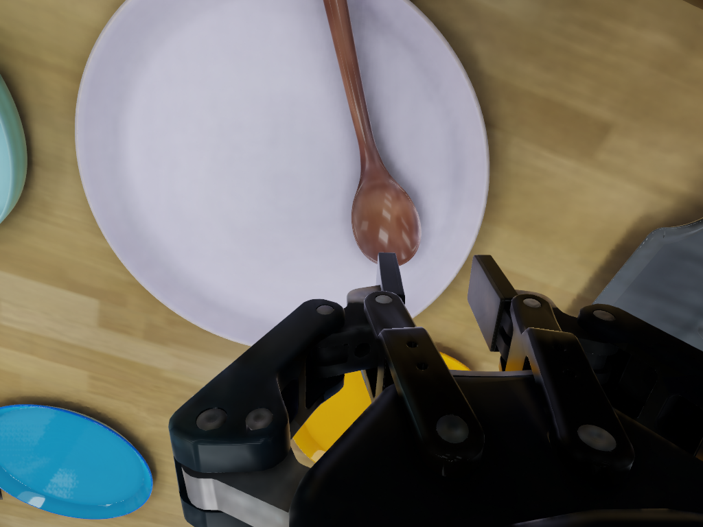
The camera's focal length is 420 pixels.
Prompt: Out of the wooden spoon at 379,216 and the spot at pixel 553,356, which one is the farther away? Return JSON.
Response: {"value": "wooden spoon at 379,216"}

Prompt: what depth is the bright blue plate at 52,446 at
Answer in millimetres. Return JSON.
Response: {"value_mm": 412}

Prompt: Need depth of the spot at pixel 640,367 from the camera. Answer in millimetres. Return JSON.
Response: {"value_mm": 115}

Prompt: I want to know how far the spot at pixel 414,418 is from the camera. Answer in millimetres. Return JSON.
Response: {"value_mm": 79}

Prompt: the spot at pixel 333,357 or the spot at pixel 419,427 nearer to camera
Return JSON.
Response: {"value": "spot at pixel 419,427"}

